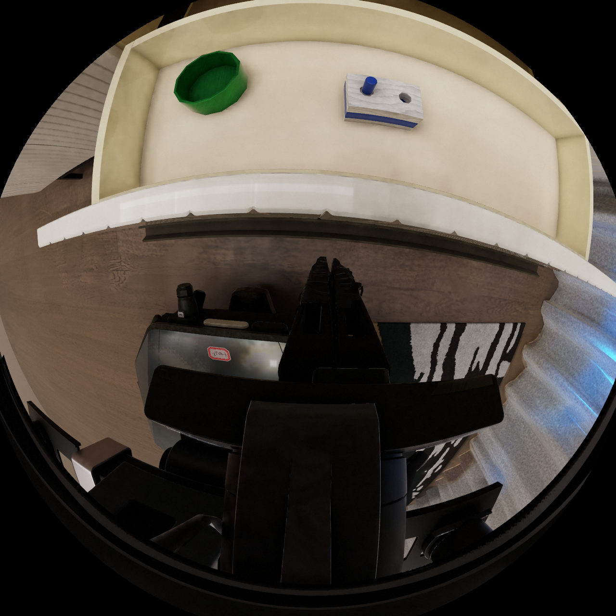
Question: How far away from the viewer does point (162, 500) sit (metres)?
Answer: ~0.131 metres.

Question: I want to know how far the green round container located at (213, 80) is from point (372, 431). (in metres)
Answer: ~0.282 metres.

Question: Depth estimate for the green round container located at (213, 80), please. (in metres)
Answer: ~0.124 metres.

Question: Please determine whether the small rectangular block located at (379, 110) is closer to the camera than the cabinet drawer located at (275, 163).
Answer: Yes.

